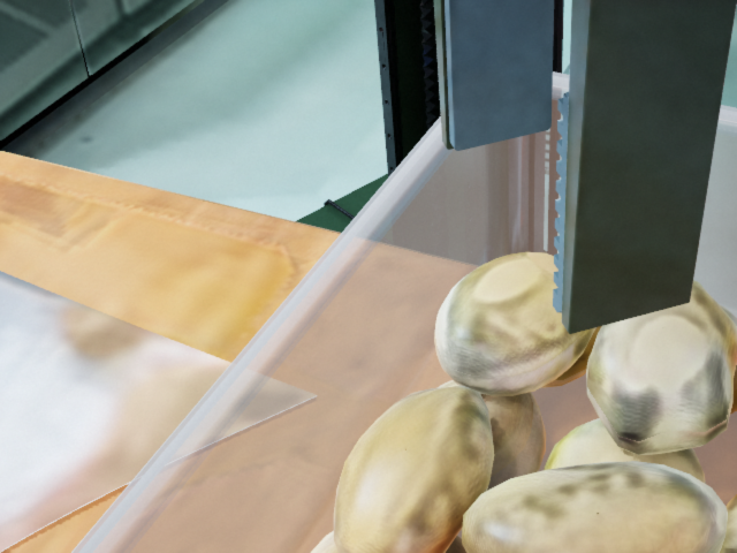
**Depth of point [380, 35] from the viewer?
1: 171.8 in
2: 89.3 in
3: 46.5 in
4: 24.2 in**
3: 46.5 in

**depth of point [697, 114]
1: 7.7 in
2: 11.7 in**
1: 7.7 in

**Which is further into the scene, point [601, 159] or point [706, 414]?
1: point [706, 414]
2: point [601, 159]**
1: point [706, 414]

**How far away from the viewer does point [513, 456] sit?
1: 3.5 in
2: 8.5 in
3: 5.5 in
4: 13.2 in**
4: 13.2 in

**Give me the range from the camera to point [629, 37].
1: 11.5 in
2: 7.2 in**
2: 7.2 in

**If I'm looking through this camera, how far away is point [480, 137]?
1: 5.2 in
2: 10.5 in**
2: 10.5 in

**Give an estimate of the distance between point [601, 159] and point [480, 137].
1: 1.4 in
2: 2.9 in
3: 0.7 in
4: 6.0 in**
2: 2.9 in

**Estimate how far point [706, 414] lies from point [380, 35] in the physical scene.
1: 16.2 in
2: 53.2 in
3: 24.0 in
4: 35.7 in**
4: 35.7 in

